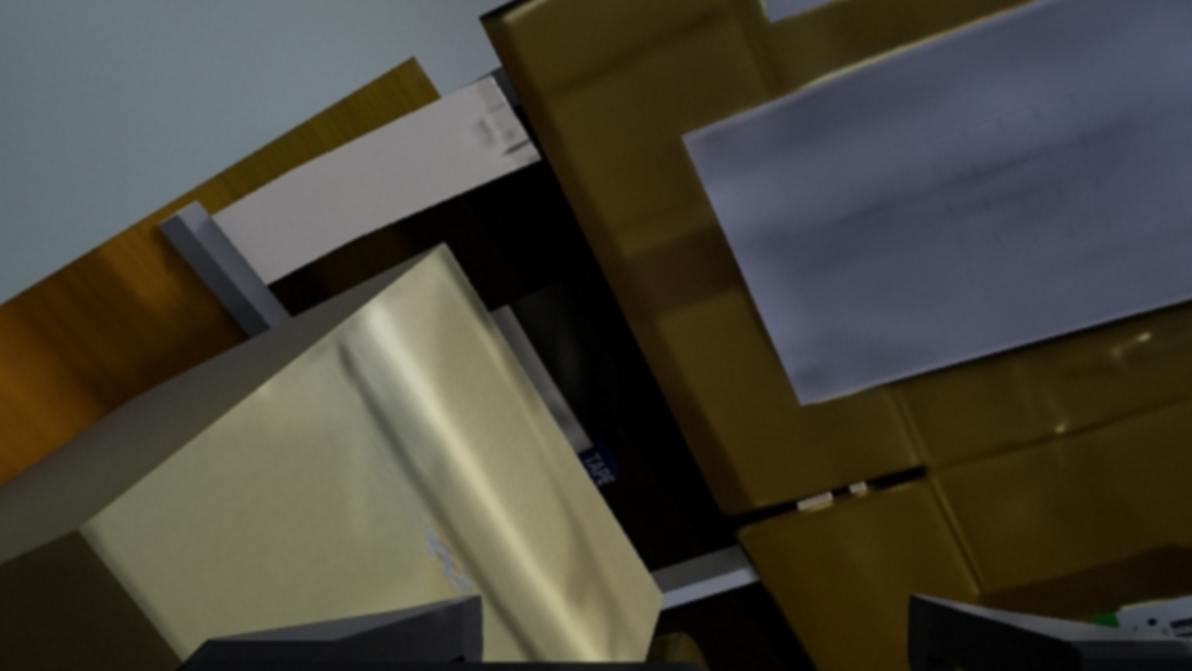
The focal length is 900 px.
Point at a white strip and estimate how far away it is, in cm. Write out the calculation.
Pixel: (347, 177)
Opposite edges: (354, 140), (392, 222)
Apparent size = sqrt((392 - 354)^2 + (222 - 140)^2) = 90 px
Real size: about 6.2 cm
Depth = focal length * real size / apparent size = 900 * 6.2 / 90 = 62.0 cm
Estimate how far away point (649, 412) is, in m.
1.134
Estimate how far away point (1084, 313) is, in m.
0.560
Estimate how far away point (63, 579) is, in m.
0.274
